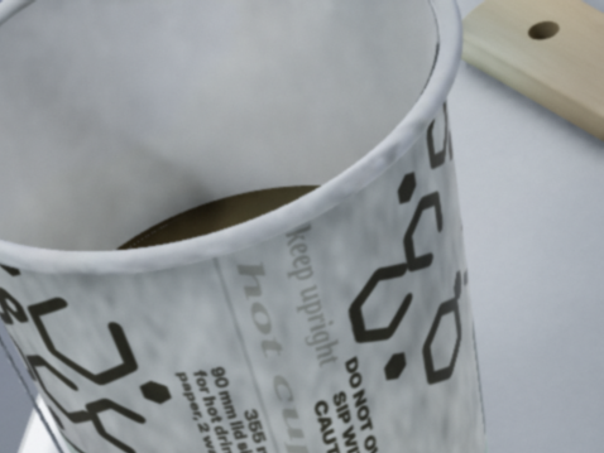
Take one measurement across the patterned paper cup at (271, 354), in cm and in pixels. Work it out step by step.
Physical size: about 7.4 cm
Edges: (15, 373), (476, 339)
Size in the image = sqrt((476 - 15)^2 + (373 - 339)^2) = 462 px
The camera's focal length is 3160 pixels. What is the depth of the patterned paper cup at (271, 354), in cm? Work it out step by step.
Depth = focal length * physical size / size in the image = 3160 * 7.4 / 462 = 50.6 cm
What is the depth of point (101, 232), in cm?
54.2
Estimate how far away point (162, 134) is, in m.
0.54
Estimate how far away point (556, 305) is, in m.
0.61
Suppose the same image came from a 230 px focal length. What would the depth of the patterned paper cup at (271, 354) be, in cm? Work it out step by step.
Depth = focal length * physical size / size in the image = 230 * 7.4 / 462 = 3.7 cm
